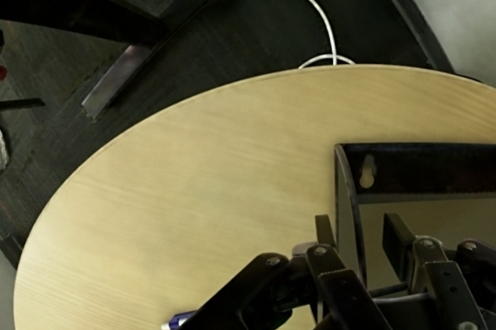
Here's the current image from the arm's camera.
The TCP reaches the point at (231, 244) after a tool-frame translation of 3 inches to the left, 2 inches down and 2 inches forward.
The end effector points straight at the point at (289, 81) after shifting 1 inch to the left and 3 inches up.
To line the gripper up with the point at (203, 241), it should move 4 inches to the left and 2 inches down.
